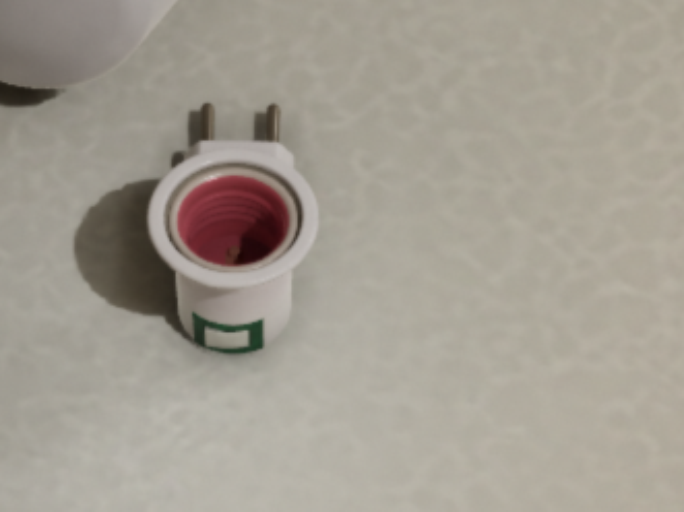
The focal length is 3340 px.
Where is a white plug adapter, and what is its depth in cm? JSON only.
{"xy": [226, 283], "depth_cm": 90.6}
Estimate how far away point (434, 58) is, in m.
1.009
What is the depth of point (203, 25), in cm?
101.7
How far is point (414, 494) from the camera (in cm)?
92.0
